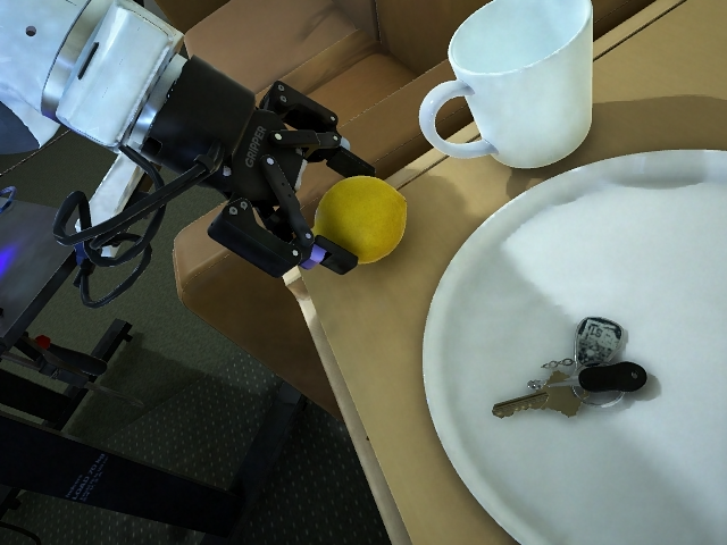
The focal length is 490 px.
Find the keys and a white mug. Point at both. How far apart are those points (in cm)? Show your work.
Keys: at (595, 332), depth ~ 28.6 cm
White mug: at (531, 98), depth ~ 31.7 cm
Gap in the image plane ~ 15.1 cm
Depth gap = 31.7 - 28.6 = 3.1 cm
Straight-line distance = sqrt(gap in the image plane**2 + depth gap**2) = sqrt(15.1**2 + 3.1**2) = 15.4 cm
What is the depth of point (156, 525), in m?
1.206
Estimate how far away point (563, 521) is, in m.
0.245
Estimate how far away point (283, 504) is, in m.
1.096
